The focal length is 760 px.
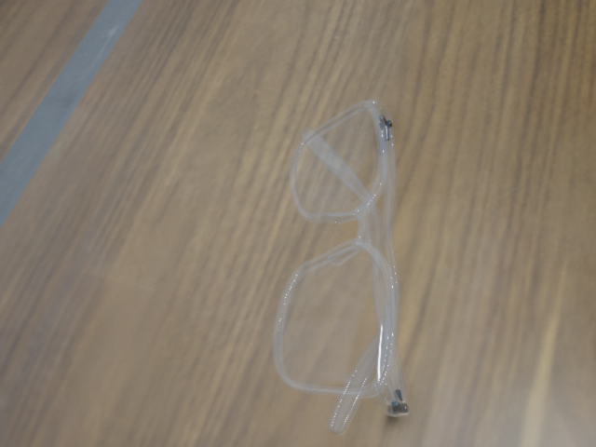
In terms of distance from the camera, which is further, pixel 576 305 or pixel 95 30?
pixel 95 30

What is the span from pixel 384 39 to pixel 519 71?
6.9 cm

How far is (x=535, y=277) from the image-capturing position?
0.986 feet

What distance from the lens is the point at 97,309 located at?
310 millimetres

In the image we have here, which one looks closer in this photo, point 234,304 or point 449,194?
point 234,304

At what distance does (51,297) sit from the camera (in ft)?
1.036

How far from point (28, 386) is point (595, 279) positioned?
225mm

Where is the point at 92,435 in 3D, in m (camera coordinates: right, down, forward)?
(-0.076, 0.078, 0.280)

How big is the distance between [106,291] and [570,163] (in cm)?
20.6

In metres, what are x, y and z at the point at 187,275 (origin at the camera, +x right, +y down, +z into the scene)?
(-0.046, 0.022, 0.316)

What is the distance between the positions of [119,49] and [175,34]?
30 mm

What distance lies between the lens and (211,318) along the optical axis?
11.94 inches

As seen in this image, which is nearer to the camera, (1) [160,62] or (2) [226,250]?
(2) [226,250]

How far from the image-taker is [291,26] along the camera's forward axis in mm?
397

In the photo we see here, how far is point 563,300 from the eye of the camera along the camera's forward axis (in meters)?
0.294

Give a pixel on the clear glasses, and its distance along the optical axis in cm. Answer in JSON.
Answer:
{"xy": [357, 343], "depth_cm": 25.9}

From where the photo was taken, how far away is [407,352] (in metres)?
0.288

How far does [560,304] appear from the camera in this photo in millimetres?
293
